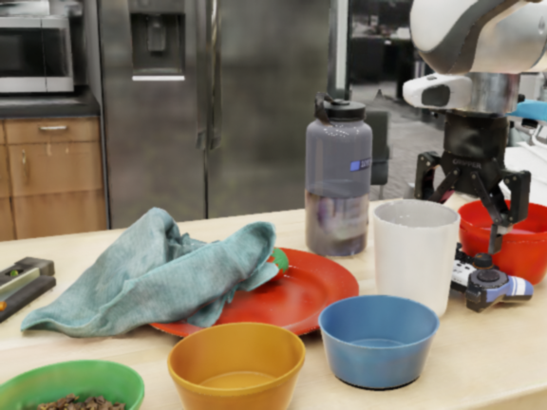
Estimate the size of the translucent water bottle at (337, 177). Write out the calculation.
True size ≈ 18.2 cm
Edges: (336, 256), (339, 122)
Size in the image = sqrt((339 - 336)^2 + (256 - 122)^2) = 134 px
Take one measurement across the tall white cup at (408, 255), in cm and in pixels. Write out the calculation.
True size ≈ 9.0 cm
Edges: (374, 250), (453, 262)
Size in the image = sqrt((453 - 374)^2 + (262 - 250)^2) = 80 px
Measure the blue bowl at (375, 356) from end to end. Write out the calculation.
True size ≈ 10.3 cm
Edges: (324, 343), (432, 343)
Size in the image = 432 - 324 = 108 px
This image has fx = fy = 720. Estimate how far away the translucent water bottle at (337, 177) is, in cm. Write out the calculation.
Distance = focal length * true size / size in the image = 720 * 18.2 / 134 = 97.8 cm
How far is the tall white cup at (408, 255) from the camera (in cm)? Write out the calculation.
Distance = focal length * true size / size in the image = 720 * 9.0 / 80 = 81.0 cm
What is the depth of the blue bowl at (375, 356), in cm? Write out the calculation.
Distance = focal length * true size / size in the image = 720 * 10.3 / 108 = 68.7 cm
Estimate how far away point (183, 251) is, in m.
0.767
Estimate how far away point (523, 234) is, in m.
0.870
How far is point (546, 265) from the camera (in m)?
0.906
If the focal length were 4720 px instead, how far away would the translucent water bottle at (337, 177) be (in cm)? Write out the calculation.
Distance = focal length * true size / size in the image = 4720 * 18.2 / 134 = 641.1 cm
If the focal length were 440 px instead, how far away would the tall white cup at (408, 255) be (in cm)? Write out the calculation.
Distance = focal length * true size / size in the image = 440 * 9.0 / 80 = 49.5 cm
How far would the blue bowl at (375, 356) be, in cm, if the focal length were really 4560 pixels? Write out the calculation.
Distance = focal length * true size / size in the image = 4560 * 10.3 / 108 = 434.9 cm
